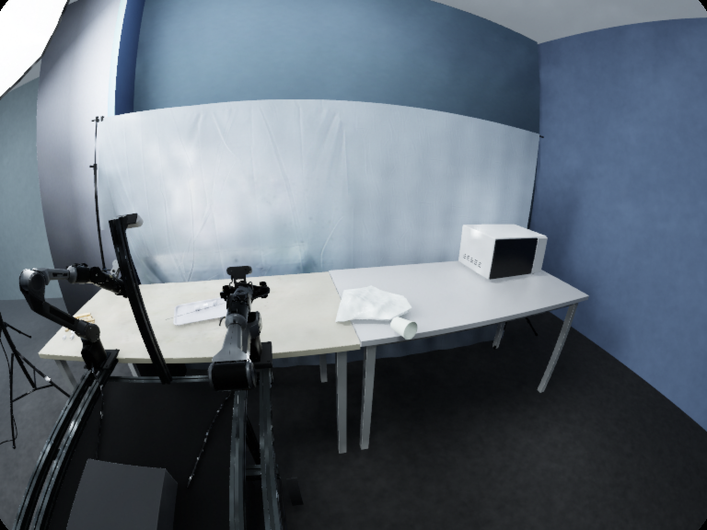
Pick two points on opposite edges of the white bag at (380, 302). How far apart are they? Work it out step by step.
True size ≈ 29.0 cm
Edge pixels: (339, 303), (408, 302)
Size in the image = √((408 − 339)² + (303 − 302)²) = 69 px
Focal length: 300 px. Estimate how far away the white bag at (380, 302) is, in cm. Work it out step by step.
Distance = focal length × true size / size in the image = 300 × 29.0 / 69 = 126.1 cm
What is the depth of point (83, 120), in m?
1.274
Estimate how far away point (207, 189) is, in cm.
146.9
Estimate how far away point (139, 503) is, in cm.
35.0
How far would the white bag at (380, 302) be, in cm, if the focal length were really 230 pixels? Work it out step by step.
Distance = focal length × true size / size in the image = 230 × 29.0 / 69 = 96.7 cm
